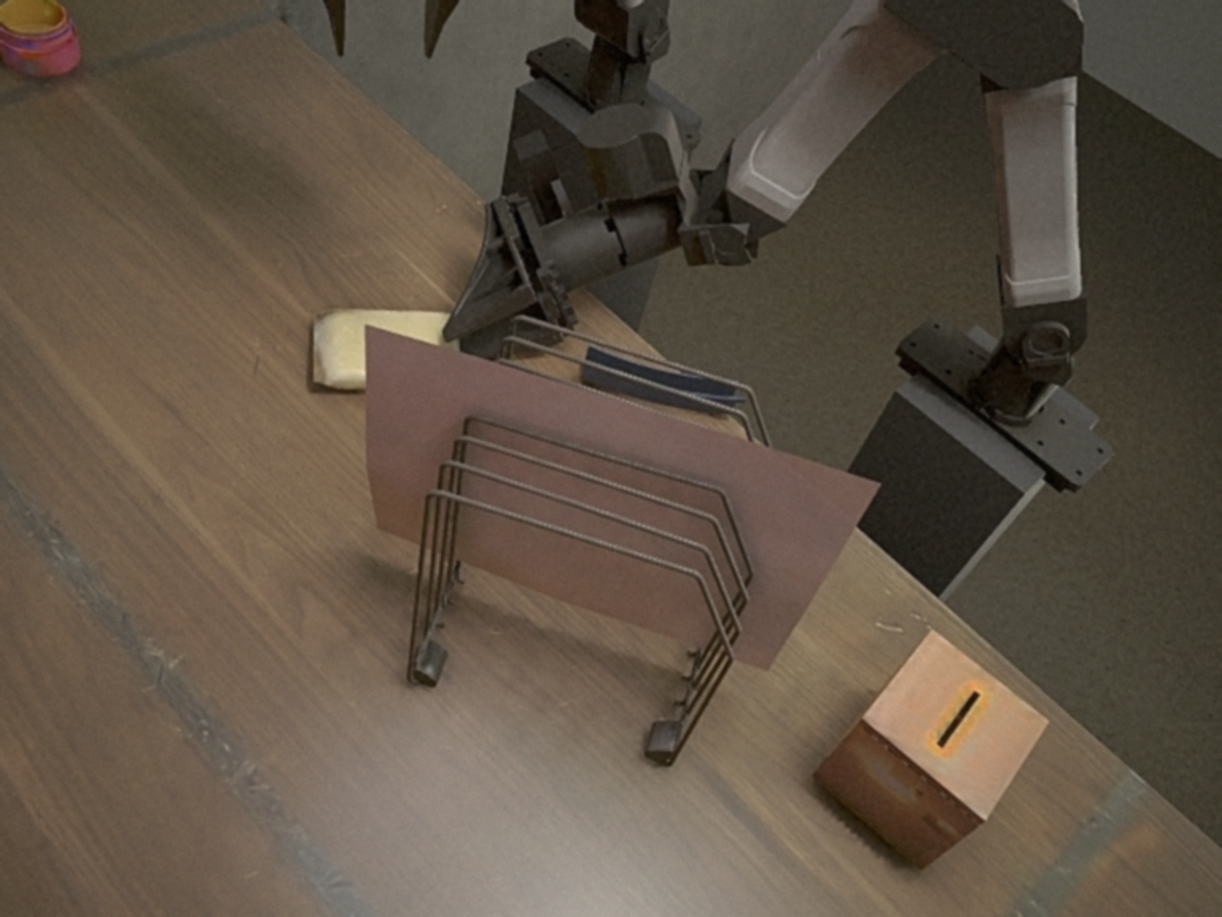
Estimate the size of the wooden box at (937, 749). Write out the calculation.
Physical size: about 12.5 cm
Edges: (873, 829), (994, 678)
Apparent size = sqrt((994 - 873)^2 + (829 - 678)^2) = 193 px
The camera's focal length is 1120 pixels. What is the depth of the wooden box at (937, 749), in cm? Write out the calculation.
Distance = focal length * physical size / apparent size = 1120 * 12.5 / 193 = 72.5 cm
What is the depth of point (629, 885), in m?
0.677
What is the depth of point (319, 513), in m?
0.793
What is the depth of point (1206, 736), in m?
1.880
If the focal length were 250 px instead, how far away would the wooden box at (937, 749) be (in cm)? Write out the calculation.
Distance = focal length * physical size / apparent size = 250 * 12.5 / 193 = 16.2 cm
